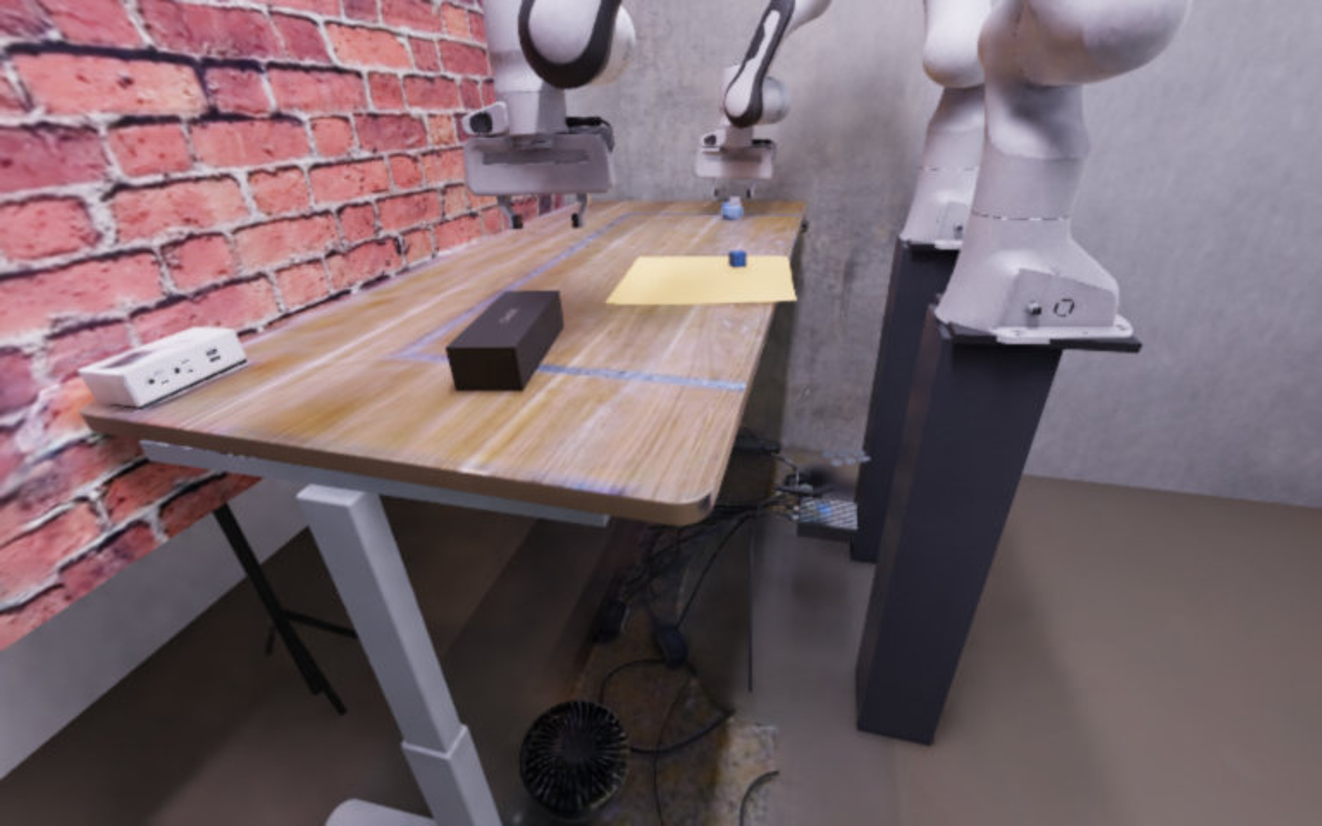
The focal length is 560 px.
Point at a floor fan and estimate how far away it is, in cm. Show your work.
Position in the image: (589, 771)
Opposite edges: (519, 761), (629, 761)
Size in the image = 629 − 519 = 110 px
True size ≈ 20.4 cm
Distance from the camera = focal length × true size / size in the image = 560 × 20.4 / 110 = 103.9 cm
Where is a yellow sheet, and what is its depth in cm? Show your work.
Position in the image: (694, 284)
Opposite edges: (623, 280), (791, 280)
Size in the image = 791 − 623 = 168 px
True size ≈ 30.1 cm
Distance from the camera = focal length × true size / size in the image = 560 × 30.1 / 168 = 100.3 cm
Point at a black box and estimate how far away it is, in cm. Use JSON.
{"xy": [489, 355], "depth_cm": 62.2}
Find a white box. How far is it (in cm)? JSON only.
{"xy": [162, 372], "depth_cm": 65.6}
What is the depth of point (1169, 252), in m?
1.505
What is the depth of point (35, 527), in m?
0.634
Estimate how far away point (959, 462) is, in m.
0.814
